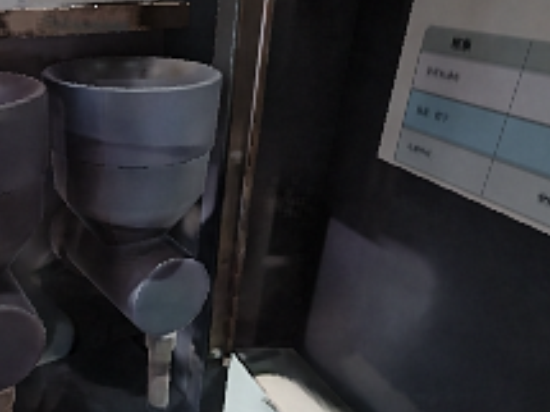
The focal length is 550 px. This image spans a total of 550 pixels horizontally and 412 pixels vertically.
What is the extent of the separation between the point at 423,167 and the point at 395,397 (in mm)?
106

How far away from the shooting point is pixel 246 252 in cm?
30.3

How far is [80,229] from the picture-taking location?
27.8 cm

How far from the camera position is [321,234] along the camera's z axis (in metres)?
0.31

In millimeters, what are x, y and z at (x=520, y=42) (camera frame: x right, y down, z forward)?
(71, -52, 210)

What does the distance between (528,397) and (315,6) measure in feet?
0.57

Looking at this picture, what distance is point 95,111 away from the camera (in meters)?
0.21

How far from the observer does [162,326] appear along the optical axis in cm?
25.7

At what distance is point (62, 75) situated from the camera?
0.810ft

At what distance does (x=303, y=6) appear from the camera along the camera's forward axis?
0.26 m

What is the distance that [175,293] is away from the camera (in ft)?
0.84

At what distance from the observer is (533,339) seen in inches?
8.61

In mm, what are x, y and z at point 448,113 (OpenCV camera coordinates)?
(57, -34, 235)

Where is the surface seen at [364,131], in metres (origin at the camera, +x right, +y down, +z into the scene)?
(0.033, -0.033, 0.272)
